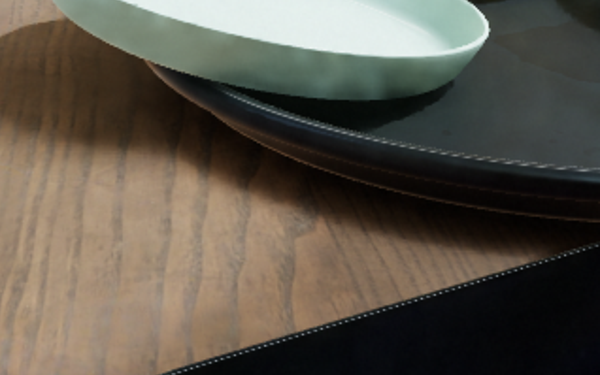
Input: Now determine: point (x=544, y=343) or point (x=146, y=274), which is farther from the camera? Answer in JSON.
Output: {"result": "point (x=146, y=274)"}
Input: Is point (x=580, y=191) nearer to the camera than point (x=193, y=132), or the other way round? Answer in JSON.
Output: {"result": "point (x=580, y=191)"}
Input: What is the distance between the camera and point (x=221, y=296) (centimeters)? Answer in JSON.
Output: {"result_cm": 31.1}
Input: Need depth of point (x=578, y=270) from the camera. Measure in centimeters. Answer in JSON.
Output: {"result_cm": 24.7}
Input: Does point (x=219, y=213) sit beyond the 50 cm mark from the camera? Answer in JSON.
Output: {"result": false}
